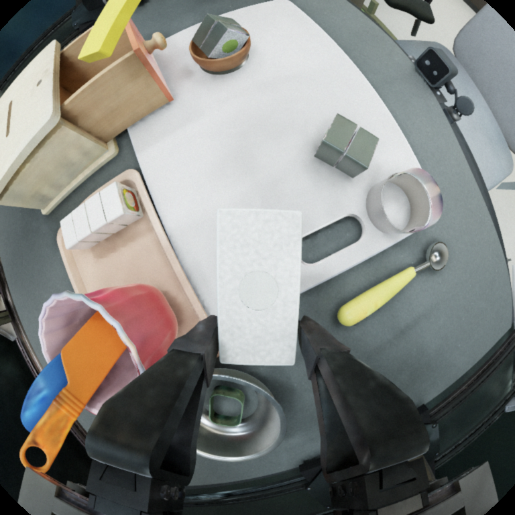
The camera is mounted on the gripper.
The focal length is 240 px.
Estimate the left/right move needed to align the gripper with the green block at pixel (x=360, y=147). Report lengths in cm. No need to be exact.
Right: 8 cm

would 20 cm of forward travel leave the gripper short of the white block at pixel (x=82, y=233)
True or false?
False

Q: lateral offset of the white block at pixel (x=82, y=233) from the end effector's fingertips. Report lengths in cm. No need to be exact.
Left: 17 cm

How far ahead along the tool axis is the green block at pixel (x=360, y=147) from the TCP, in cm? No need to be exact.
Approximately 11 cm

